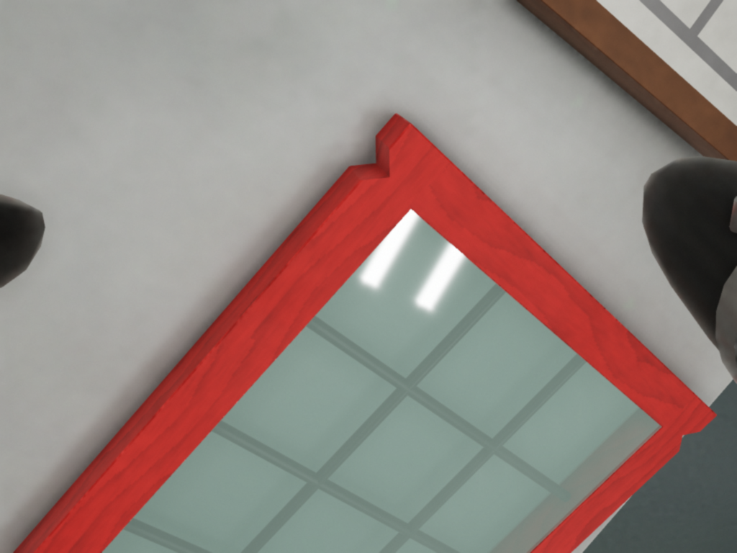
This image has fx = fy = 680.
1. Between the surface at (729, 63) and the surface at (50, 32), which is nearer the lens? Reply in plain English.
The surface at (50, 32), it seems.
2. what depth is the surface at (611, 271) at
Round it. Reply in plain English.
Depth: 16 cm.
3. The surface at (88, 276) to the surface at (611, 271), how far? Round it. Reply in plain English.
That's roughly 12 cm.
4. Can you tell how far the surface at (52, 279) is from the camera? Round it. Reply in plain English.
Approximately 13 cm.
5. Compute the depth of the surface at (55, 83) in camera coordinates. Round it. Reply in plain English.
Looks like 12 cm.
